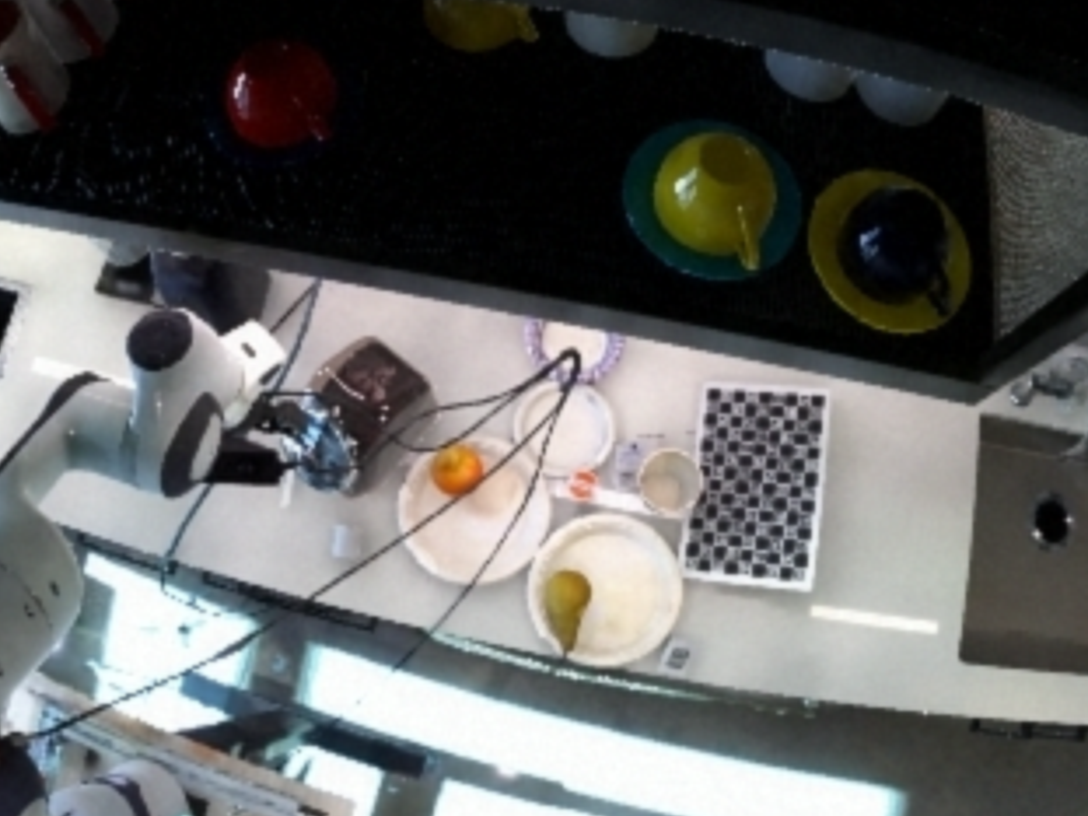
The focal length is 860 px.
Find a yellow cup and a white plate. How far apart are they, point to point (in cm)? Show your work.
Yellow cup: pixel (725, 197), depth ~ 59.6 cm
White plate: pixel (620, 565), depth ~ 121.2 cm
Gap across the image ~ 42.1 cm
Depth gap = 121.2 - 59.6 = 61.6 cm
Total distance = sqrt(gap across the image**2 + depth gap**2) = sqrt(42.1**2 + 61.6**2) = 74.6 cm
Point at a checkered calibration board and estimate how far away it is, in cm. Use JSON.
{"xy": [729, 541], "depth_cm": 119.0}
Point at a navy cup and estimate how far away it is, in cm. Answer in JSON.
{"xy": [904, 236], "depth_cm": 57.6}
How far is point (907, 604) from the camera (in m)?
1.17
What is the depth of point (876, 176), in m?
0.65
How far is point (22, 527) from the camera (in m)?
0.59
